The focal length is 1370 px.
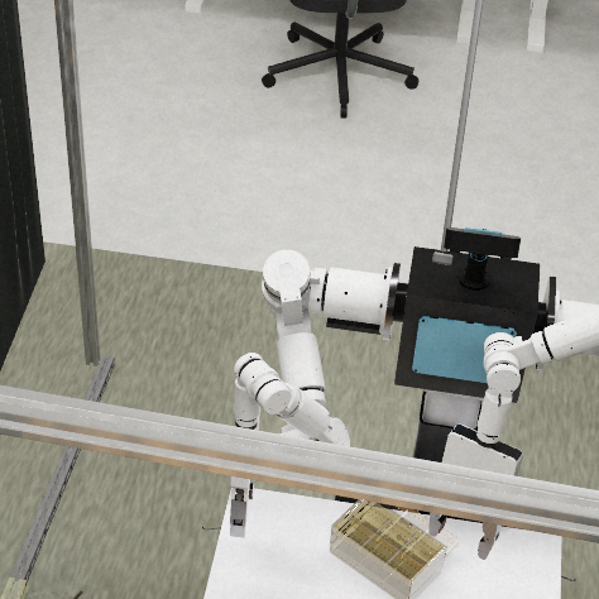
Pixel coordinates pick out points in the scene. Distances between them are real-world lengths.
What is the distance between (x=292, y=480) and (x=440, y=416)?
1.792 m

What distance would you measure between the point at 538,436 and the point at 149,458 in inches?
115.95

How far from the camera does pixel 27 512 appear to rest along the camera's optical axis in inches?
156.83

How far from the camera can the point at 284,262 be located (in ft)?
10.030

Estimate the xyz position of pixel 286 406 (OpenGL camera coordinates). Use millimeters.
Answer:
(-27, -216, -2779)

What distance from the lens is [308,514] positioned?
10.822 feet

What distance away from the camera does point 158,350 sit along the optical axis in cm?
450.4

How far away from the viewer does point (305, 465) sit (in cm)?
147.3

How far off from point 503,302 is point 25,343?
2033mm

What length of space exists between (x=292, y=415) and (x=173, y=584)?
1163 millimetres

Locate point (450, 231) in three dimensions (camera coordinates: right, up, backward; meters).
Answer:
(0.314, 0.141, -2.883)

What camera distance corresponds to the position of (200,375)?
4.428 meters

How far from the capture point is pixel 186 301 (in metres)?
4.687

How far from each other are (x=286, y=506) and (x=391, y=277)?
63.8 cm

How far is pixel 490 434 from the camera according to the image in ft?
9.242

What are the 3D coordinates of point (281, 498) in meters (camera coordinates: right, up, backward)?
(-0.045, -0.484, -3.332)

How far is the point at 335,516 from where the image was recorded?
3.300 meters

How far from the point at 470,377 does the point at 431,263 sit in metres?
0.276
